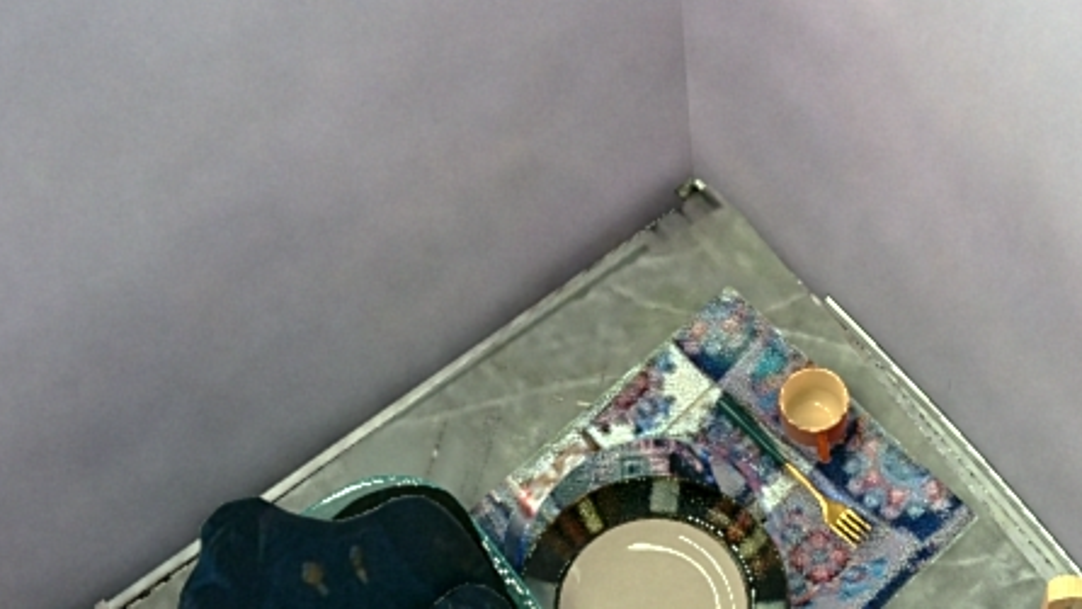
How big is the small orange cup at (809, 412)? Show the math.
True size ≈ 6.8 cm
Edge pixels: (795, 442), (831, 371)
Apparent size = √((831 - 795)² + (442 - 371)²) = 80 px
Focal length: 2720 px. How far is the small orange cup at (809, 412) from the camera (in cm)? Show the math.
Depth = focal length · true size / apparent size = 2720 · 6.8 / 80 = 231.2 cm
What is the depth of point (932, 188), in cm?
207.5
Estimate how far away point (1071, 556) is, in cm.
230.7
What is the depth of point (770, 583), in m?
2.287
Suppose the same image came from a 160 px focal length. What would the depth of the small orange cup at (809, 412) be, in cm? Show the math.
Depth = focal length · true size / apparent size = 160 · 6.8 / 80 = 13.6 cm
